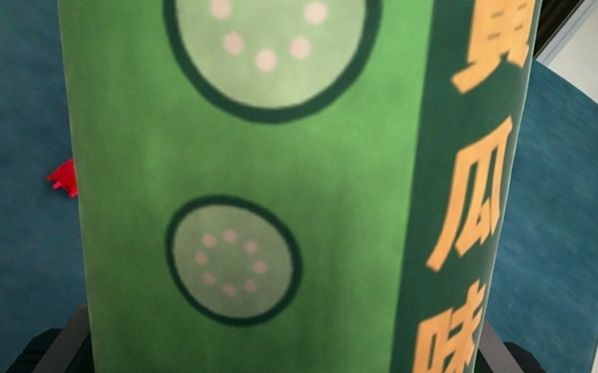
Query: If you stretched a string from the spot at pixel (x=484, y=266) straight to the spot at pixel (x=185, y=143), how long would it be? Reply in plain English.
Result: 1.8 inches
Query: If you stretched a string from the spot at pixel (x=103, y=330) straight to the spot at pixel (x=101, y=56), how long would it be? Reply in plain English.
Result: 1.7 inches
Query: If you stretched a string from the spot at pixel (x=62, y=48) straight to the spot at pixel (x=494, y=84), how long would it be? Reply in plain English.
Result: 2.1 inches
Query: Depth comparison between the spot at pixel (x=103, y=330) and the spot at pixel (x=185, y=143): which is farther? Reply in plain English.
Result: Probably the spot at pixel (x=103, y=330).
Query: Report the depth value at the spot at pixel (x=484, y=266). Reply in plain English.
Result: Around 4.1 inches.
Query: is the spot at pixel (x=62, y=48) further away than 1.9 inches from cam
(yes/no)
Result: yes
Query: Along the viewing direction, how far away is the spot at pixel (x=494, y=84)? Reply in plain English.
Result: The spot at pixel (x=494, y=84) sits about 3.5 inches away.
